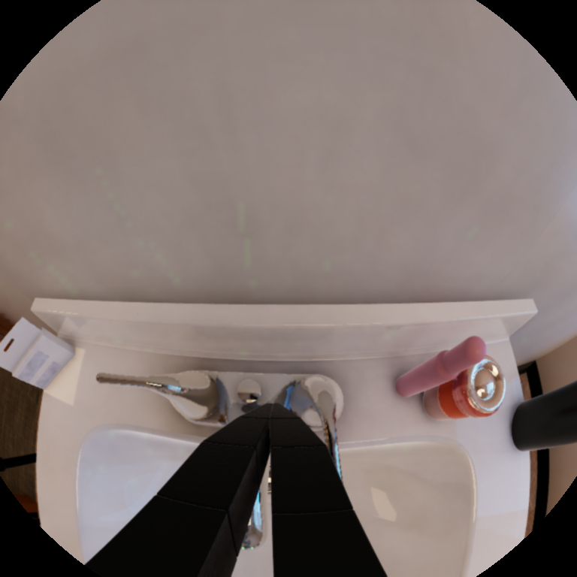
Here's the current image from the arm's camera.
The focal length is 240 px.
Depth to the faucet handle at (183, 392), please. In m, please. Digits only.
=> 0.141
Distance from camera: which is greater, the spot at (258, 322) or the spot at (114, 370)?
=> spot at (114, 370)
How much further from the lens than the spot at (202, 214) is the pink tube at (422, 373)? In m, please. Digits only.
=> 0.031
